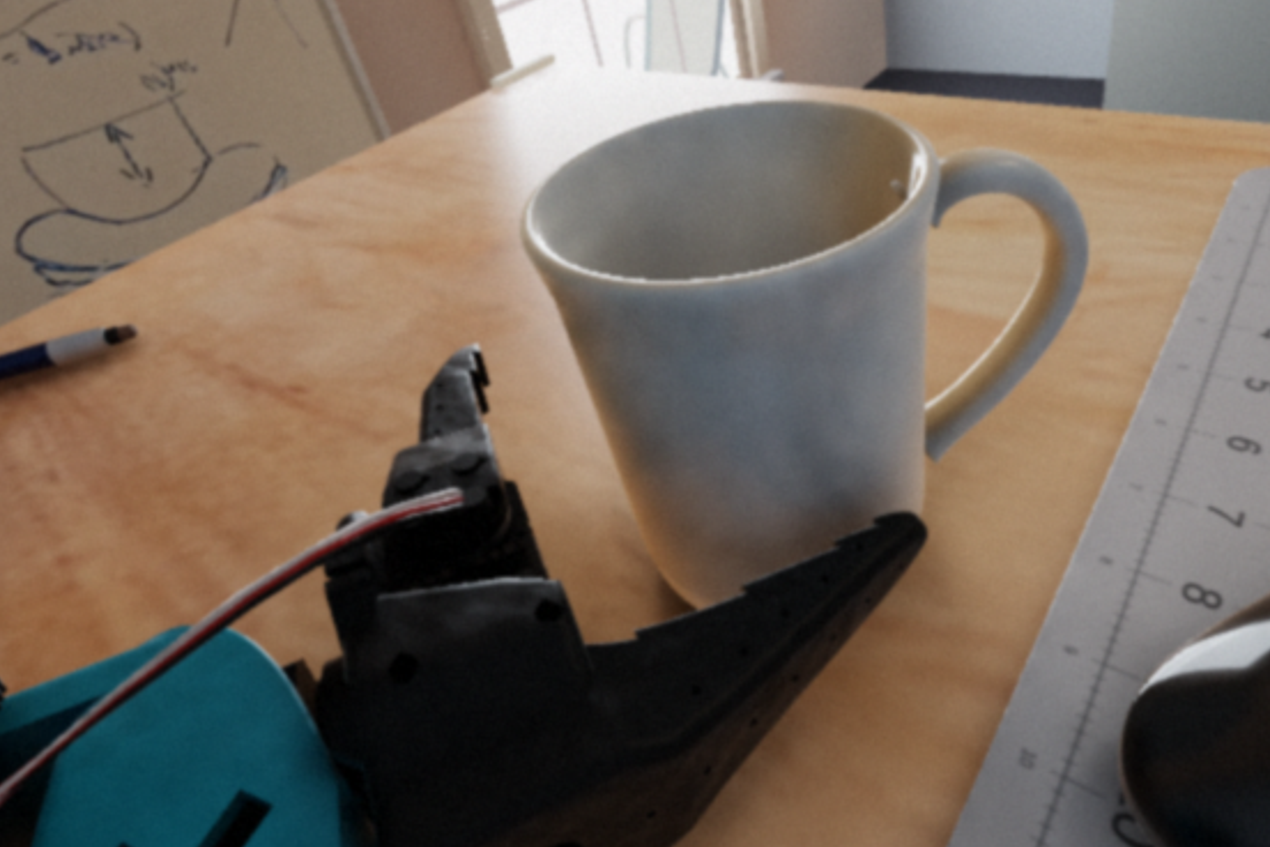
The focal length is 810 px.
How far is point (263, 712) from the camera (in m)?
0.118
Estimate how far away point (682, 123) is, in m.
0.184
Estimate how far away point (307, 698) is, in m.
0.128
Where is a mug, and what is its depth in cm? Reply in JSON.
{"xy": [693, 350], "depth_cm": 13.2}
